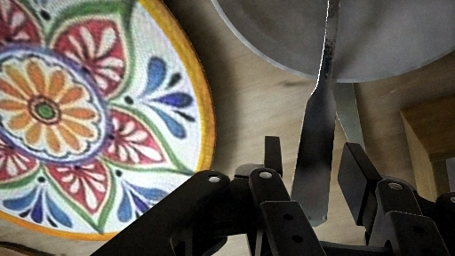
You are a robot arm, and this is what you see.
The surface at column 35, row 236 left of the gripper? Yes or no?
yes
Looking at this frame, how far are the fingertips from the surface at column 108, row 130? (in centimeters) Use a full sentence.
Distance from the claw tips to the surface at column 108, row 130 is estimated at 16 cm.
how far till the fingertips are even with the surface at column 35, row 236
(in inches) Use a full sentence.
The gripper's remaining advance to be level with the surface at column 35, row 236 is 5 in.
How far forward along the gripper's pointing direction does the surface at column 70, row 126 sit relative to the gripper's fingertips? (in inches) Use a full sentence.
The forward offset of the surface at column 70, row 126 from the gripper's fingertips along the gripper's axis is 3 in.
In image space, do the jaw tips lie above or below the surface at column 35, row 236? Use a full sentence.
The jaw tips appear above the surface at column 35, row 236 in the shot.
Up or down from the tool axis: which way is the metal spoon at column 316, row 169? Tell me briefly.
It's down.
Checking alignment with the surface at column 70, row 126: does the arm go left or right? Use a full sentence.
The lateral correction needed for the surface at column 70, row 126 is to the left.
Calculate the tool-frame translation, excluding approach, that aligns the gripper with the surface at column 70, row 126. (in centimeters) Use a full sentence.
The gripper should go 17 cm to the left and 2 cm down.
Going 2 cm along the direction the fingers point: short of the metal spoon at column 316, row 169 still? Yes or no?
no
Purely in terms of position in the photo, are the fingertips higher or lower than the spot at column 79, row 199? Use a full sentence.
In the photo, the fingertips appear higher than the spot at column 79, row 199.
